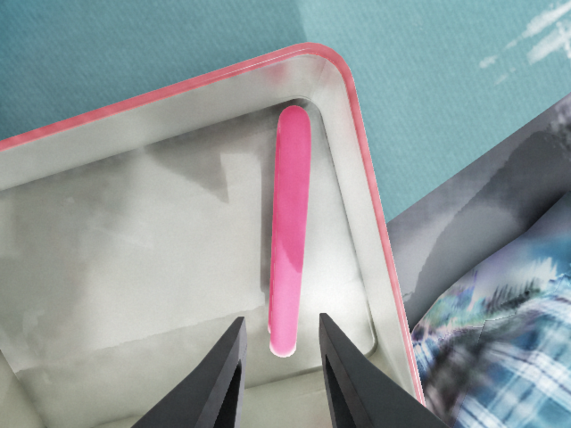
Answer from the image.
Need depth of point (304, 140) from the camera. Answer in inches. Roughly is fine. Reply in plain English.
4 inches, roughly.

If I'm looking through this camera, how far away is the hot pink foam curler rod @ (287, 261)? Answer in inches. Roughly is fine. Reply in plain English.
The depth is 5 inches.

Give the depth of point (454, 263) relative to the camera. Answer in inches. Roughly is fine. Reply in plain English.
Looks like 6 inches.

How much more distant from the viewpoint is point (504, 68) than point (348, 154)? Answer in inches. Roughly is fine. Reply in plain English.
The gap is 1 inch.

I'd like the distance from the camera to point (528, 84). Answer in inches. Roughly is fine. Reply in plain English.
It's about 5 inches away.

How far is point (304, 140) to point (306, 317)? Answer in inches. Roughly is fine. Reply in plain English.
About 4 inches.

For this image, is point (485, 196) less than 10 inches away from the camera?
yep

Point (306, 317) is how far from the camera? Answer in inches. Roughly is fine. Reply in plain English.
Somewhere near 6 inches.

